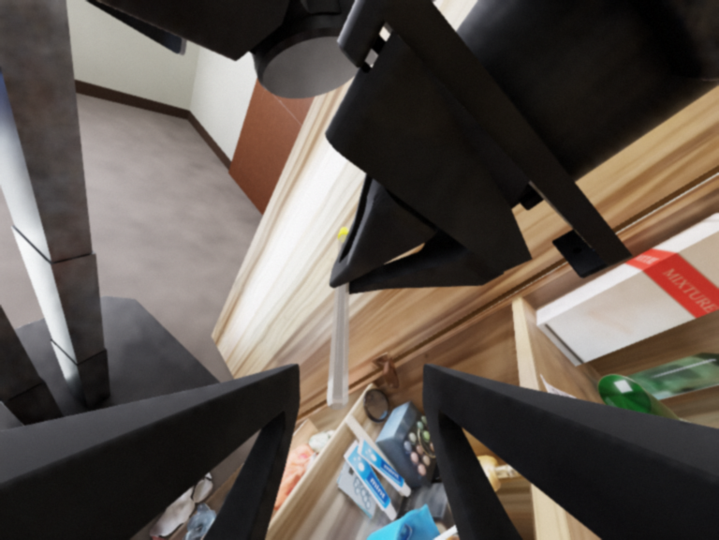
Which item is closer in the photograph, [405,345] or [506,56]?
[506,56]

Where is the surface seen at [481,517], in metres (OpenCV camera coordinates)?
(0.024, 0.048, 0.045)

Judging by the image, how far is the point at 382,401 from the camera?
0.548m

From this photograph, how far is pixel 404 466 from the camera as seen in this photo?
1.489ft

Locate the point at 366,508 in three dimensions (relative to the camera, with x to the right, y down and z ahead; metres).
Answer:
(0.012, 0.415, 0.401)

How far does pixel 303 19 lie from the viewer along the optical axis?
0.624ft

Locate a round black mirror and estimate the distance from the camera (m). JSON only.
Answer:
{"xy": [380, 404], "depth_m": 0.541}

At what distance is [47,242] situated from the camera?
11.34 inches

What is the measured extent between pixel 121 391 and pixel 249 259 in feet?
1.930

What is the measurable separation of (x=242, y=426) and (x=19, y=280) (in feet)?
5.414

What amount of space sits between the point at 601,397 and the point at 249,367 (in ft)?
3.506

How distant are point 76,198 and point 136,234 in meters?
1.423

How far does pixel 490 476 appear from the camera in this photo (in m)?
0.408

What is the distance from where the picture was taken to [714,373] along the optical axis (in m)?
0.249

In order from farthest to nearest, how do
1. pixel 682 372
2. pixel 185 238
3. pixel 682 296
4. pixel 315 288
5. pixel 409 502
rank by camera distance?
pixel 185 238
pixel 315 288
pixel 409 502
pixel 682 372
pixel 682 296

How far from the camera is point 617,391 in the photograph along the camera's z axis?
25.2cm

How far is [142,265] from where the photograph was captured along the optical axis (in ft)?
4.100

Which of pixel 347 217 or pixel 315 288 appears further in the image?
pixel 315 288
